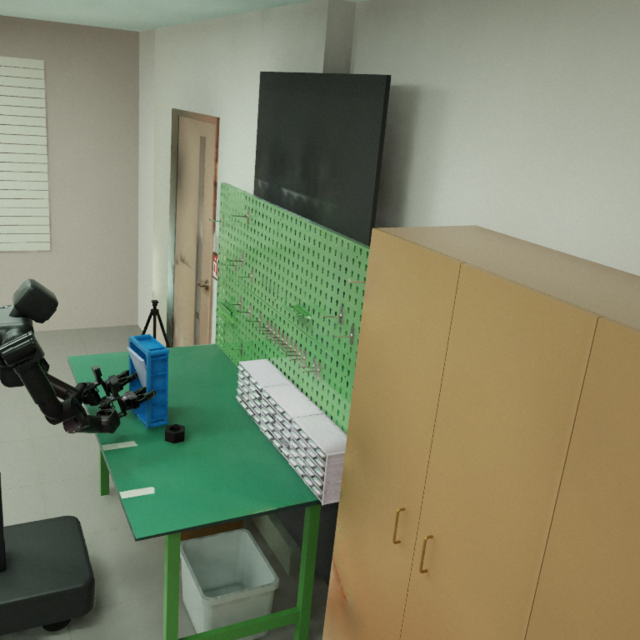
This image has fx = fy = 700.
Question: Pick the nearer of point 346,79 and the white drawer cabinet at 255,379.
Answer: Point 346,79

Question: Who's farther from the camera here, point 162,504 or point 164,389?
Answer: Point 164,389

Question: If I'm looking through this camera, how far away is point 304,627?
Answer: About 3.13m

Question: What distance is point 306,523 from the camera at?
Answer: About 2.98m

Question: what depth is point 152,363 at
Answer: About 3.15m

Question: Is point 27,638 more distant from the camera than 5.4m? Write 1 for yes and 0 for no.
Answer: 0

